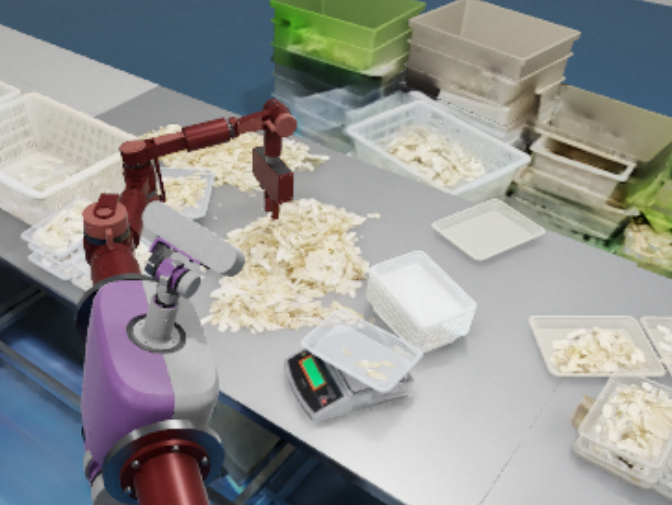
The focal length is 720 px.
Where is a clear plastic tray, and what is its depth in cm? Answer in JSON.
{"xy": [364, 336], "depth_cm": 167.9}
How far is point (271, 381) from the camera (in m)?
1.697
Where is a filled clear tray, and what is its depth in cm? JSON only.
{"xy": [650, 394], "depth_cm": 153.8}
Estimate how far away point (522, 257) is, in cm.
203.6
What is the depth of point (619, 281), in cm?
195.5
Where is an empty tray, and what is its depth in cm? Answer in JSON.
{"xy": [470, 234], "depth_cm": 211.4}
